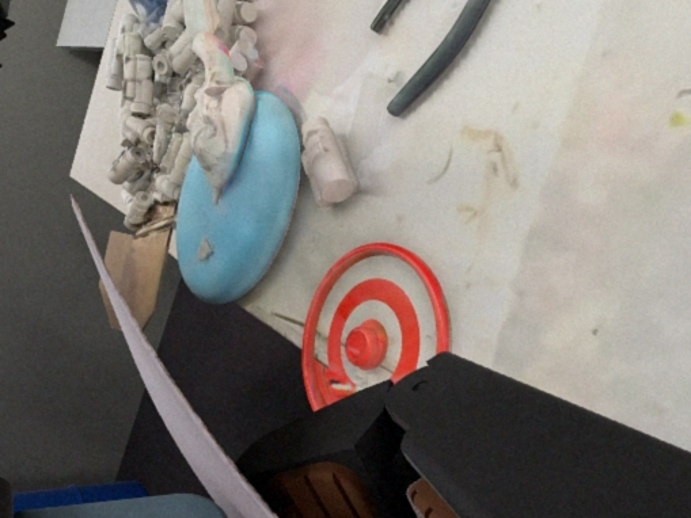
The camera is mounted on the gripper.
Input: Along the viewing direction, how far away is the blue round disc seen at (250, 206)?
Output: 35.9 centimeters
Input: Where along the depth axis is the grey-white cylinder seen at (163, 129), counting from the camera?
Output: 48.6 centimeters
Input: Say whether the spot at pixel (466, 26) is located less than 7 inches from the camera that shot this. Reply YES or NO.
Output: NO
